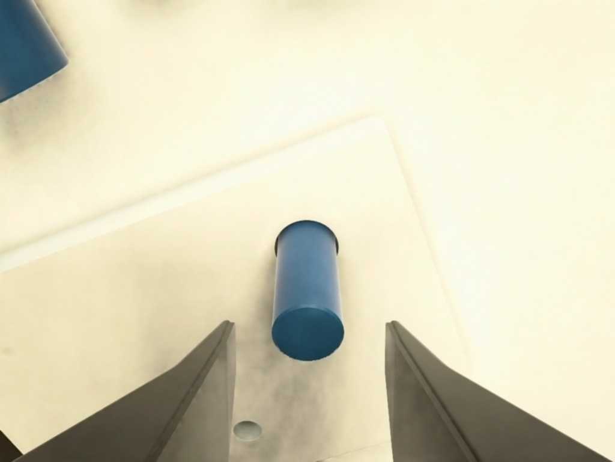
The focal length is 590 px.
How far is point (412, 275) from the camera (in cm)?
16.4
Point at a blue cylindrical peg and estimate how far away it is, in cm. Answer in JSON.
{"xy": [301, 329], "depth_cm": 12.8}
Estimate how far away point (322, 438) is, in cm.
19.6
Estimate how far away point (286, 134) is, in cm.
15.9
